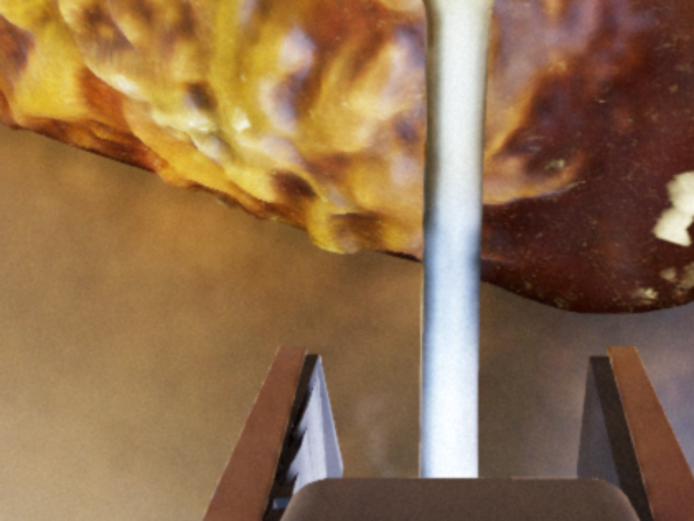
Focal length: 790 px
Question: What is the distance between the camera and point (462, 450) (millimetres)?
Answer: 136 mm

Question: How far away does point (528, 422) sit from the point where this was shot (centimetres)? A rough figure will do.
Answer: 22 cm

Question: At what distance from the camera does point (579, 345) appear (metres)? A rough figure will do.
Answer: 0.23 m

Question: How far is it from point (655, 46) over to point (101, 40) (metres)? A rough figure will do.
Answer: 0.12 m

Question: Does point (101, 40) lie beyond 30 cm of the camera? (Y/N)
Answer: N

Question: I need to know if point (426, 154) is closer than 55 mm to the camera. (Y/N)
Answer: N

